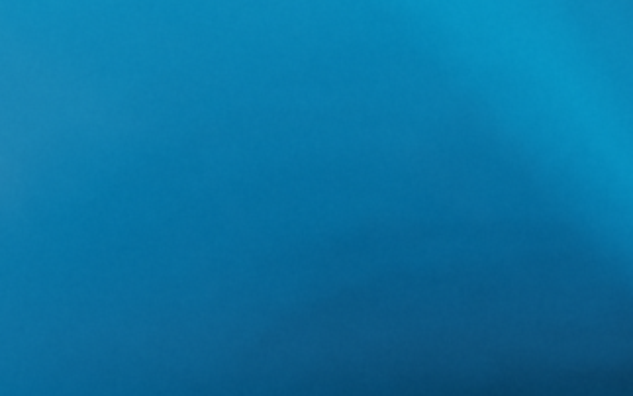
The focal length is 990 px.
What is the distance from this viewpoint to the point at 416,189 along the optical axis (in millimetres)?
125

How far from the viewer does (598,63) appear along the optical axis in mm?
120

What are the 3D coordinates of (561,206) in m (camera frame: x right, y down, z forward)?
(0.031, 0.001, 0.124)

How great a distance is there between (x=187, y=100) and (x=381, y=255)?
3.1 centimetres

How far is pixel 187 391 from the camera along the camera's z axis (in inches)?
5.18

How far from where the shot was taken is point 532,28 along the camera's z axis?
12.0 cm

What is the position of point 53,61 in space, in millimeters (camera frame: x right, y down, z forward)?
(-32, -17, 124)

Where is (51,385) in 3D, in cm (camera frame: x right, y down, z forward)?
(-3.4, 2.4, 13.2)

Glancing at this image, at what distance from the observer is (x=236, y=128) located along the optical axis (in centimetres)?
12.4

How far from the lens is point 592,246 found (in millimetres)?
125

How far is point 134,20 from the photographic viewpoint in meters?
0.122

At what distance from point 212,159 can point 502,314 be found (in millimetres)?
42

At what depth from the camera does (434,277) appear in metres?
0.127

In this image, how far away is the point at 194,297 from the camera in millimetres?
129

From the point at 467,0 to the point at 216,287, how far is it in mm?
48

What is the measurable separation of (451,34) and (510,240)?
0.089ft

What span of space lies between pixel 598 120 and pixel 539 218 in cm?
1.4
